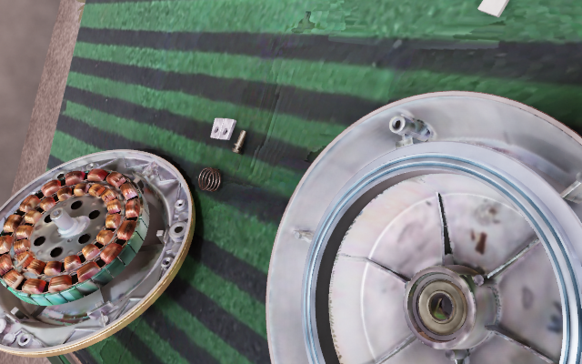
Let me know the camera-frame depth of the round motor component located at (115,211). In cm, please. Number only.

43.2

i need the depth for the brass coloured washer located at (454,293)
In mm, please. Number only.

250

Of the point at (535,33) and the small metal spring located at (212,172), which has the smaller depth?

point at (535,33)

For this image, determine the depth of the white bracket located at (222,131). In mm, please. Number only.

436

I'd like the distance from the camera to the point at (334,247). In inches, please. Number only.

11.5

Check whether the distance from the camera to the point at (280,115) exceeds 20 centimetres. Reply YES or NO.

YES

